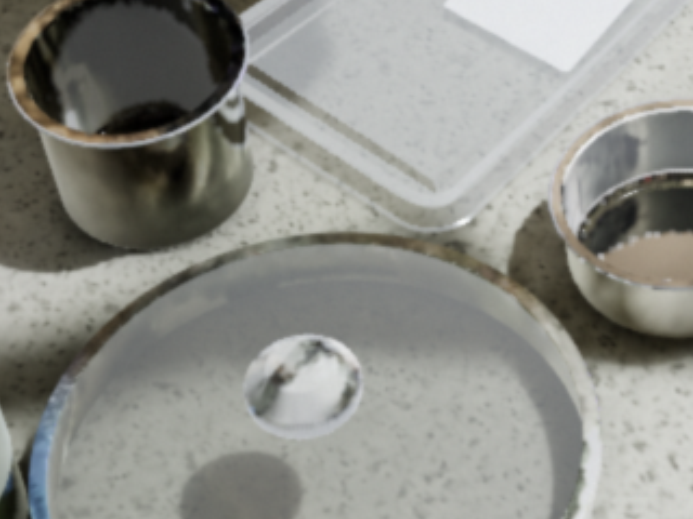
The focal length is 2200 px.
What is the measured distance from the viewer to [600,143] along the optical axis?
93.4 centimetres

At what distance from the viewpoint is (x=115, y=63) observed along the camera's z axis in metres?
1.000

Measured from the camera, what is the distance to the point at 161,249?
970mm

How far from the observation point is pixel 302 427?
31.84 inches

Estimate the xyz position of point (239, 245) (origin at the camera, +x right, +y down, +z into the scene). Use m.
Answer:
(-0.046, -0.006, 0.966)

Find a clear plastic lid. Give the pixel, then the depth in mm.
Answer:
(518, 14), 1039 mm

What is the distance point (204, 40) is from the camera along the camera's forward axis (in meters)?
0.978

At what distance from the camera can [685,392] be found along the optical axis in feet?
2.901

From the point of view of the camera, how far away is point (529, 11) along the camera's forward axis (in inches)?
40.91

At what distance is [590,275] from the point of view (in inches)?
35.29

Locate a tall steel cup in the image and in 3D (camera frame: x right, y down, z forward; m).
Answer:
[120, 117], at (-0.103, -0.064, 1.022)

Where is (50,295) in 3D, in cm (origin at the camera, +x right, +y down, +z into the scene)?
(-12.7, 1.6, 95.9)
